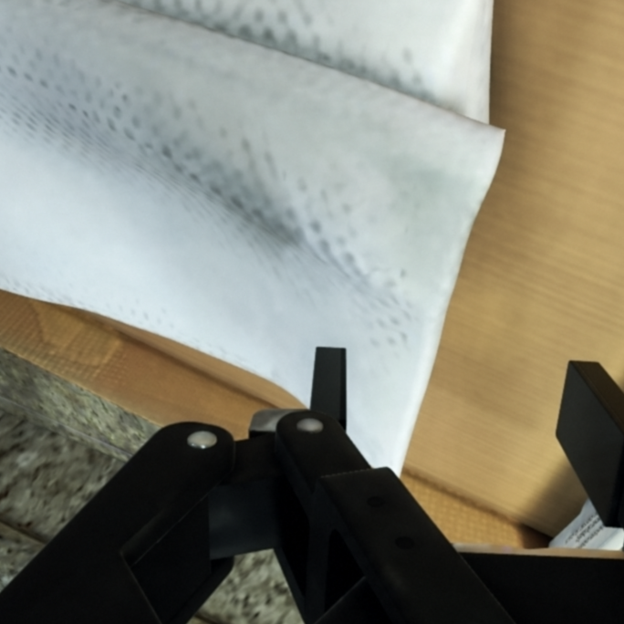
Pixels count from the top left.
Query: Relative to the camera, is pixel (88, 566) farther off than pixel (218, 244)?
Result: no
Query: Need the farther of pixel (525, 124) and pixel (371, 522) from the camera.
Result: pixel (525, 124)
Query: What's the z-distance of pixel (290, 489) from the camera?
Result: 120 mm
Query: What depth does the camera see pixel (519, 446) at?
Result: 315 mm
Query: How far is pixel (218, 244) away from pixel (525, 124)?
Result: 109 mm
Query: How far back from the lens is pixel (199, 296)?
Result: 270 mm
